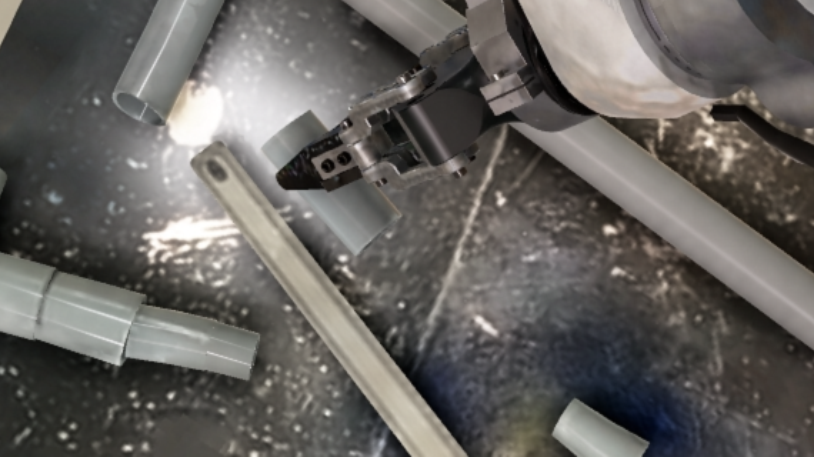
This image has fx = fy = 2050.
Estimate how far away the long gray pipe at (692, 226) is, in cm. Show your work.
Physical size ≈ 2.7 cm
Edge pixels: (677, 248), (713, 199)
Size in the image = √((713 − 677)² + (248 − 199)²) = 61 px
Distance = focal length × physical size ÷ size in the image = 2050 × 2.7 ÷ 61 = 90.7 cm
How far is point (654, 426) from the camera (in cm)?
88.9
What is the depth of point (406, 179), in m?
0.761
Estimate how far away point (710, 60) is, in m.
0.664
